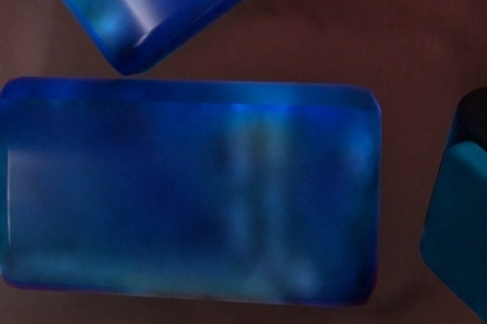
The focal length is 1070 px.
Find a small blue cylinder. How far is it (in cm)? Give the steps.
Position in the image: (220, 189)
Edge pixels: (182, 298), (188, 80)
Span in pixels = sqrt((188 - 182)^2 + (298 - 80)^2) = 218 px
Real span ≈ 3.6 cm
Depth = focal length * real span / span in pixels = 1070 * 3.6 / 218 = 17.7 cm
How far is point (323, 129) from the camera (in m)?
0.17
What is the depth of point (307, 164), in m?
0.17
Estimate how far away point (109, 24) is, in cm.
17.0
